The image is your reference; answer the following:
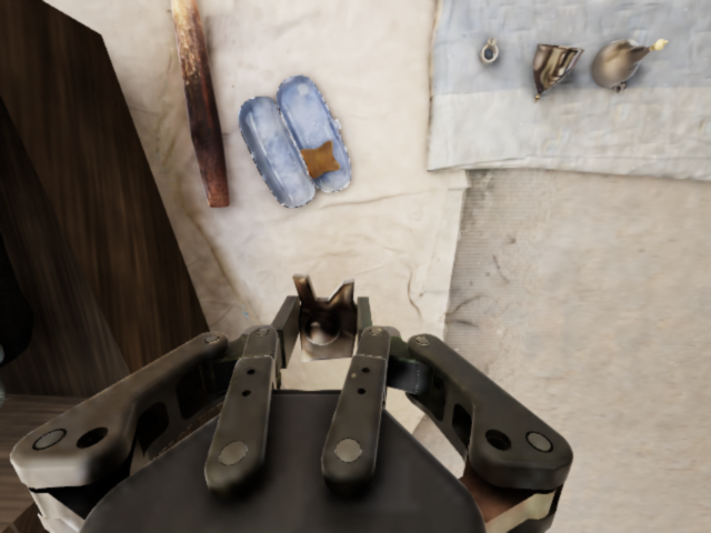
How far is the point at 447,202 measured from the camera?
42.6 centimetres

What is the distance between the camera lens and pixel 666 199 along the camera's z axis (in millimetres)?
415

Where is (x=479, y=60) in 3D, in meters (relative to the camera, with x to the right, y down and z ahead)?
(0.161, -0.269, 0.367)

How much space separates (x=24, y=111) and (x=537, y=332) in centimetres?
71.7

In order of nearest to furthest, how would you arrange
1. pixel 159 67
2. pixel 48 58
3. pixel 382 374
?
pixel 382 374, pixel 48 58, pixel 159 67

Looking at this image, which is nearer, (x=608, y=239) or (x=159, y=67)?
(x=159, y=67)

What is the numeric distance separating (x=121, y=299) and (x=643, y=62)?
72.2 centimetres

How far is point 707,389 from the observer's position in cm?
49.7

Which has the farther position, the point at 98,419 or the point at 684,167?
the point at 684,167

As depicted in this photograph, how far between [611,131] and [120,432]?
0.56m

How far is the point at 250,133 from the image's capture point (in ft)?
1.29

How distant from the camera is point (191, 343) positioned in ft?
0.35

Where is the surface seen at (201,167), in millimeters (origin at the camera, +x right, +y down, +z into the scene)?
(-215, -139, 393)

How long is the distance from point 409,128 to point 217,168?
10.92 inches

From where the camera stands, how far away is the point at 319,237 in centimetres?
44.7

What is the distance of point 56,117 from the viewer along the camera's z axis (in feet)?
1.00

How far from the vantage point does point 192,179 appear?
0.43 m
